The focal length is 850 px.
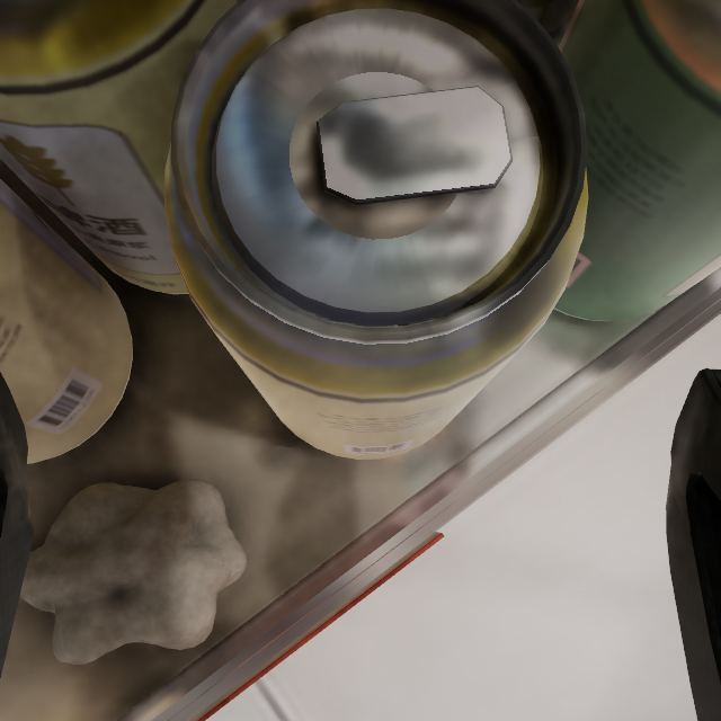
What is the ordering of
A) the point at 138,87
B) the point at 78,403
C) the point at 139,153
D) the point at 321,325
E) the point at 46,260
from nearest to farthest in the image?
the point at 321,325, the point at 138,87, the point at 139,153, the point at 46,260, the point at 78,403

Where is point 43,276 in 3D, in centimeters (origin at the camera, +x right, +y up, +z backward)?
(-6.8, 1.8, -18.1)

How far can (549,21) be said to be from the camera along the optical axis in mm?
195

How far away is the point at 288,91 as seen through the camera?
12.0 centimetres

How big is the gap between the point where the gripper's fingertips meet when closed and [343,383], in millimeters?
18

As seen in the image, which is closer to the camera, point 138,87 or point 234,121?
point 234,121

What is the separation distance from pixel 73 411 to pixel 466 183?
0.14 m

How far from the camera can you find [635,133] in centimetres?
15.6

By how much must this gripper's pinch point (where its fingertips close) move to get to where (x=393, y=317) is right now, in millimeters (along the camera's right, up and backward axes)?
(7, 12, -12)

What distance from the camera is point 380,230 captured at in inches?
4.56

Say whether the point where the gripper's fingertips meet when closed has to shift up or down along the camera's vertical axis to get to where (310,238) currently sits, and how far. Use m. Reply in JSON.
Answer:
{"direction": "up", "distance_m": 0.023}

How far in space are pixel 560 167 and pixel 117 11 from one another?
7.0 centimetres

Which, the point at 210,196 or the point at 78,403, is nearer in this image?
the point at 210,196

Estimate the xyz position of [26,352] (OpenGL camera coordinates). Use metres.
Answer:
(-0.070, 0.002, -0.179)

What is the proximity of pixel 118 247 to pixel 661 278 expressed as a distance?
0.14 metres

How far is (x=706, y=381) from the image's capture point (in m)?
0.10

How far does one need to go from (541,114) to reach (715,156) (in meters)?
0.04

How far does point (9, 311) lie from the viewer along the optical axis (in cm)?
16.6

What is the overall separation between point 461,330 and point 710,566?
0.136 feet

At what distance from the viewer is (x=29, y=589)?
228mm

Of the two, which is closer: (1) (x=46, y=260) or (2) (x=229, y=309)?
(2) (x=229, y=309)

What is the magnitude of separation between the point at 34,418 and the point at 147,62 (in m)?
0.10

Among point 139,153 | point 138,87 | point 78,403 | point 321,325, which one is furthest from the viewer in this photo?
point 78,403

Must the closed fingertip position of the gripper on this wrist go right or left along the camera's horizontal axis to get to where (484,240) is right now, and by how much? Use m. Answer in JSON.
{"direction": "right", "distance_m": 0.019}

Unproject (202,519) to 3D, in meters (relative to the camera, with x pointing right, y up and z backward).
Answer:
(-0.044, -0.045, -0.237)

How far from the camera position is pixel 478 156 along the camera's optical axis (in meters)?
0.12

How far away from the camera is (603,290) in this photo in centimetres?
22.7
